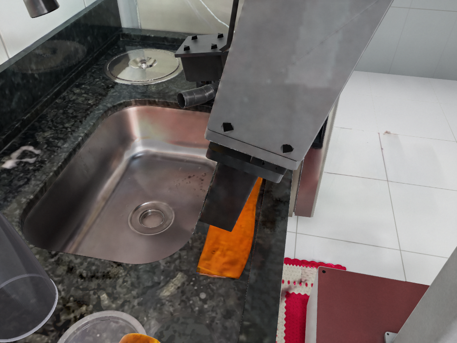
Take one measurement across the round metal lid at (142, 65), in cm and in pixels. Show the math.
True span ≈ 20.3 cm
Opposite edges: (108, 65), (178, 65)
Span in pixels = 178 - 108 = 70 px
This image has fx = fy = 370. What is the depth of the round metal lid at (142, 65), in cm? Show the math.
Depth = focal length × true span / span in pixels = 370 × 20.3 / 70 = 107.3 cm
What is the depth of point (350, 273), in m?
1.27
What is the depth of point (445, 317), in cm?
79.0
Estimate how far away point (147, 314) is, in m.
0.51
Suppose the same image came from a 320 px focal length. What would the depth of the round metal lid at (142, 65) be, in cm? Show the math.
Depth = focal length × true span / span in pixels = 320 × 20.3 / 70 = 92.8 cm
